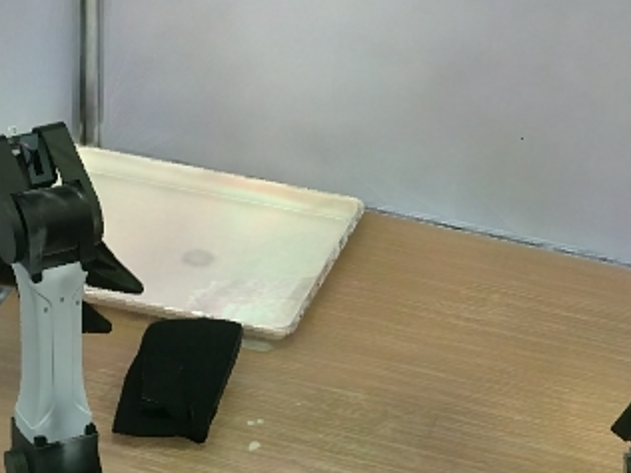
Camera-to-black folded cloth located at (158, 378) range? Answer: 3.98 m or so.
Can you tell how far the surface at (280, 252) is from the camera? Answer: Roughly 4.27 m from the viewpoint.
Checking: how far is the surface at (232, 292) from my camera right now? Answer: The surface at (232, 292) sits about 4.20 m away.
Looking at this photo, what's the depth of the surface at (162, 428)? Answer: Depth: 3.94 m.
